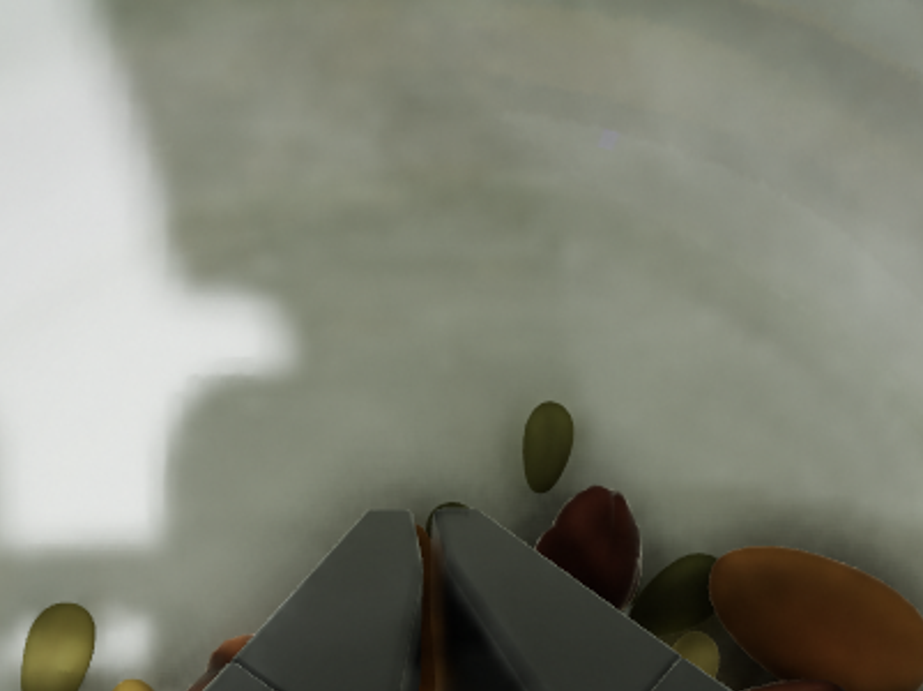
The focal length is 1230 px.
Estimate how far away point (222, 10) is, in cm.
10.3
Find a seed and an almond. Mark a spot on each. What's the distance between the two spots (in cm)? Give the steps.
Seed: pixel (49, 650), depth ≈ 11.8 cm
Almond: pixel (857, 609), depth ≈ 11.4 cm
Offset in the image plane ≈ 7.6 cm
Depth offset = 11.8 - 11.4 = 0.4 cm
Distance = sqrt(offset in the image plane^2 + depth offset^2) = sqrt(7.6^2 + 0.4^2) = 7.6 cm
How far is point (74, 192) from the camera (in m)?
0.112
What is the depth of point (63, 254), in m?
0.115
